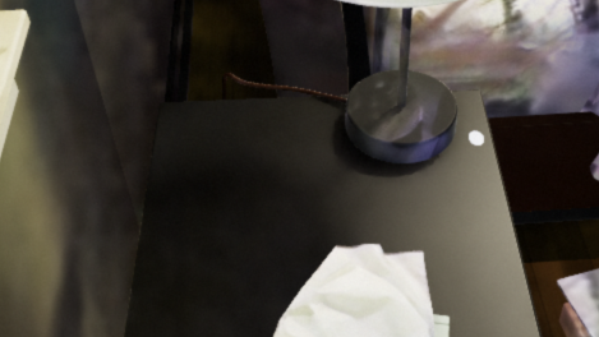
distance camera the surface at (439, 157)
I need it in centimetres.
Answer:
87
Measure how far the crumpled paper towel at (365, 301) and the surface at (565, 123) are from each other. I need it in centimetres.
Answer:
70
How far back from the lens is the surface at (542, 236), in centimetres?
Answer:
162
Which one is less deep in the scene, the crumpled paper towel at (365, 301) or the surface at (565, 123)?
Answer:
crumpled paper towel at (365, 301)
